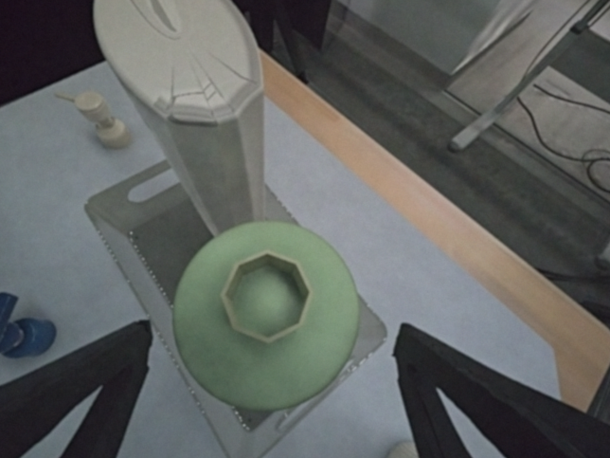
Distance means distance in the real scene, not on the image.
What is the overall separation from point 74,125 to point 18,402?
1.429ft

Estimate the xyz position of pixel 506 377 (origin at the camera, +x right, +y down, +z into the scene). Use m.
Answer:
(0.046, 0.035, 0.059)

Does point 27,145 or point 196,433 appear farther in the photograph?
point 27,145

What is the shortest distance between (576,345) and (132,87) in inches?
19.49

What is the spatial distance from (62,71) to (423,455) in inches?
60.46

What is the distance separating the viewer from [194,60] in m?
0.100

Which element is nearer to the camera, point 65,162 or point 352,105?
point 65,162

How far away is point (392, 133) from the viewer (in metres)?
1.235

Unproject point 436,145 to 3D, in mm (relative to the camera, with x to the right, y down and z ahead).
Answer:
(587, -369, 1235)

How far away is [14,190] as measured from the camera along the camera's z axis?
0.294 metres

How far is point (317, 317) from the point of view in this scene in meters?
0.099

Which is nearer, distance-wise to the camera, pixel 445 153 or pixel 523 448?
pixel 523 448

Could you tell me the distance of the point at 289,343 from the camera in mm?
93

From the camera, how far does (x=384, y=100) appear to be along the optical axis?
132.0 cm

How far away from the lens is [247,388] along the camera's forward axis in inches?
3.47

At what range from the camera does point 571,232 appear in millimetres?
1122

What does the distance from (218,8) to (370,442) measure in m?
0.337

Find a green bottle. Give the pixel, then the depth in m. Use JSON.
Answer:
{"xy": [285, 343], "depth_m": 0.092}

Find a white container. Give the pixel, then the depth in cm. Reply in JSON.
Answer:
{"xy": [187, 51], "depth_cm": 10.1}
